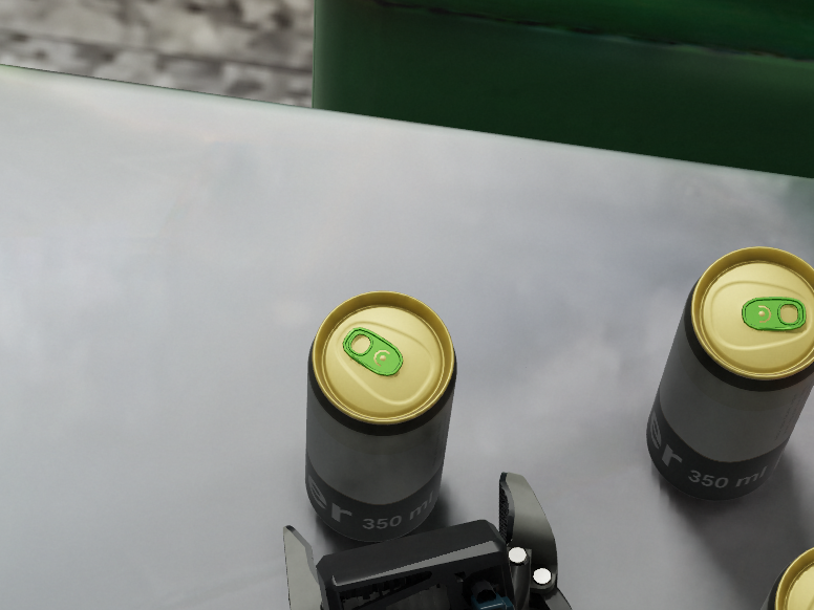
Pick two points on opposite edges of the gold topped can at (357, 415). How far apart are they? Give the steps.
Physical size ≈ 5.6 cm
Endpoints: (306, 414), (449, 417)
Apparent size = √((449 - 306)² + (417 - 414)²) = 143 px
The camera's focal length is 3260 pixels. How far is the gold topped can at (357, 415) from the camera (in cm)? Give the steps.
Distance from the camera = focal length × physical size / apparent size = 3260 × 5.6 / 143 = 127.7 cm
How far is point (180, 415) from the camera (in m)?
1.392
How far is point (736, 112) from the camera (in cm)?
189.7
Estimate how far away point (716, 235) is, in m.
1.409
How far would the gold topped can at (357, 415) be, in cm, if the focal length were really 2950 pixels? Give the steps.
Distance from the camera = focal length × physical size / apparent size = 2950 × 5.6 / 143 = 115.5 cm
